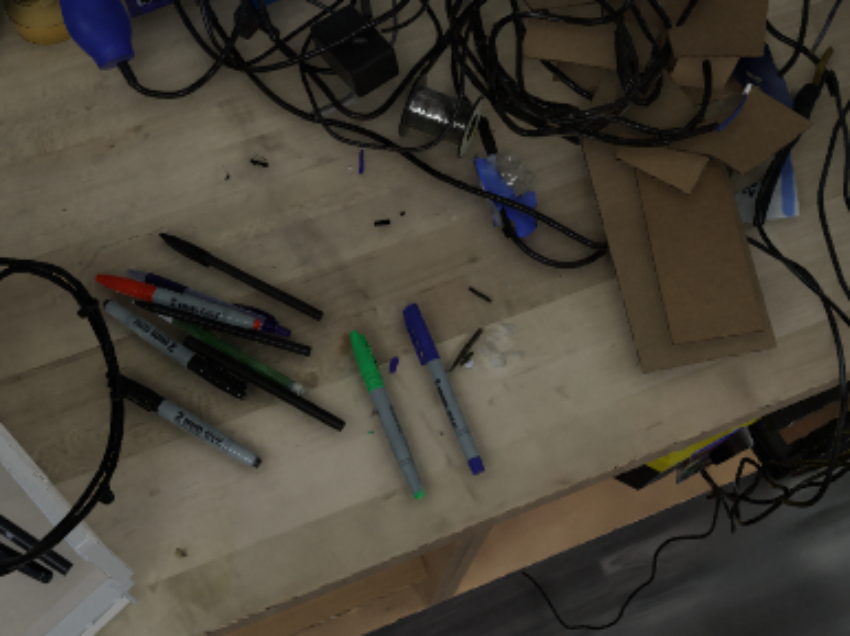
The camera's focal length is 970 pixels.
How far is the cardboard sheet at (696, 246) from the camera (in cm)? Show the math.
Physical size ≈ 11.9 cm
Endpoints: (684, 194), (718, 338)
Size in pixels = √((718 − 684)² + (338 − 194)²) = 148 px
Depth = focal length × physical size / size in pixels = 970 × 11.9 / 148 = 78.0 cm
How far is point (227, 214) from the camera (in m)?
0.794
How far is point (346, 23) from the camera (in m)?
0.833
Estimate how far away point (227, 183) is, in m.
0.807
